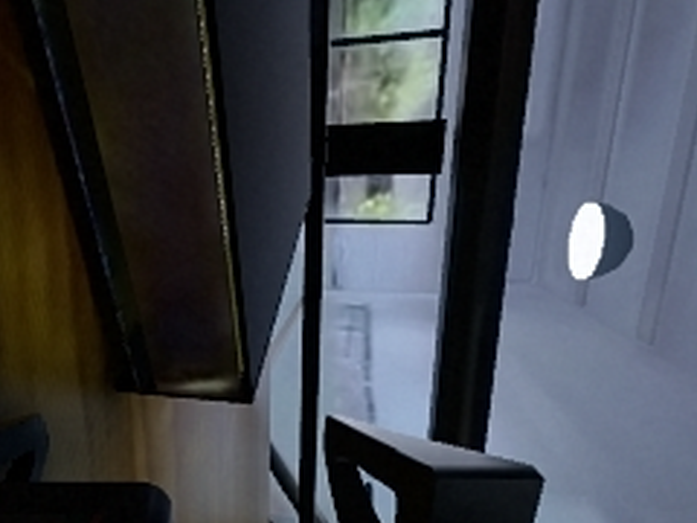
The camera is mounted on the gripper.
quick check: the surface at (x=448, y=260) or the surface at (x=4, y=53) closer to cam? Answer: The surface at (x=448, y=260) and the surface at (x=4, y=53) differ in depth, and the closer of them is the surface at (x=4, y=53).
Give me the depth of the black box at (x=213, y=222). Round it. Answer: The z-distance from the camera to the black box at (x=213, y=222) is 17 centimetres.
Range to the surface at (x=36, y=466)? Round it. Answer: From where the picture was taken, the surface at (x=36, y=466) is about 14 centimetres away.
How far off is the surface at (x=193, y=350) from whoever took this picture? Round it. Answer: The photo places the surface at (x=193, y=350) at a depth of 20 centimetres.
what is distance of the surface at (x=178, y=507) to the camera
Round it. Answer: Looking through the camera, the surface at (x=178, y=507) is about 32 centimetres away.
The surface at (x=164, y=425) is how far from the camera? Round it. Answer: The depth of the surface at (x=164, y=425) is 29 centimetres.
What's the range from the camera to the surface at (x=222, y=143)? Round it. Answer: The distance from the camera to the surface at (x=222, y=143) is 17 centimetres.
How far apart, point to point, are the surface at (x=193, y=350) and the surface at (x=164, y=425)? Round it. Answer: Measured in 3D, the distance from the surface at (x=193, y=350) to the surface at (x=164, y=425) is 12 centimetres.
